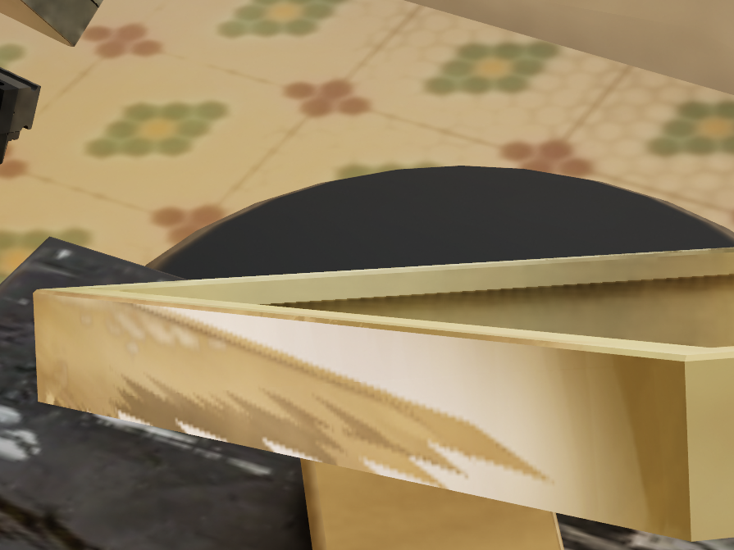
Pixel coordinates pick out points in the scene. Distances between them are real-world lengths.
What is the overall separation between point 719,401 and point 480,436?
0.224 feet

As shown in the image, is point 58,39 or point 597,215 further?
point 597,215

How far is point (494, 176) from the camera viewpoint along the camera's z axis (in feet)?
4.562

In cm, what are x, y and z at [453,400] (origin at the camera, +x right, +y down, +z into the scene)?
(1.4, 2.0, 49.9)

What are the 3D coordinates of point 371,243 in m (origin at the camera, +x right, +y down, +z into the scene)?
(0.002, -0.014, 1.347)

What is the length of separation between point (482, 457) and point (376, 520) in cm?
29.4

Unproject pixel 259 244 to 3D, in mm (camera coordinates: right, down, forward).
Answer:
(-47, -13, 1351)

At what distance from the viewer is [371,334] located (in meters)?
0.528

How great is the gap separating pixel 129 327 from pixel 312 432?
10.1cm

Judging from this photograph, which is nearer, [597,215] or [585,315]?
[585,315]

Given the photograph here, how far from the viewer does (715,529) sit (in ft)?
1.411

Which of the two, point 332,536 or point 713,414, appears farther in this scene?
point 332,536

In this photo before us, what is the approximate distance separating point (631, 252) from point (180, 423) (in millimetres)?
738

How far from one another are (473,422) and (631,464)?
2.08 inches

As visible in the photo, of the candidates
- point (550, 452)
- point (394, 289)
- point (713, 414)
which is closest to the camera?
point (713, 414)

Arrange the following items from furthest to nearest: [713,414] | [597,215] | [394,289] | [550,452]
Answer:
[597,215] > [394,289] > [550,452] > [713,414]

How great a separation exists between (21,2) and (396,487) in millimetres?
207

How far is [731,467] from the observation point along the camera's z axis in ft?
1.413

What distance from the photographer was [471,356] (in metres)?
0.491

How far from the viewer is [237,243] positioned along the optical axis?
1.352 m

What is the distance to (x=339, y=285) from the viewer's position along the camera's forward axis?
727 millimetres

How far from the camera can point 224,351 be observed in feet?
1.951

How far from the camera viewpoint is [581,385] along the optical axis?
456 millimetres
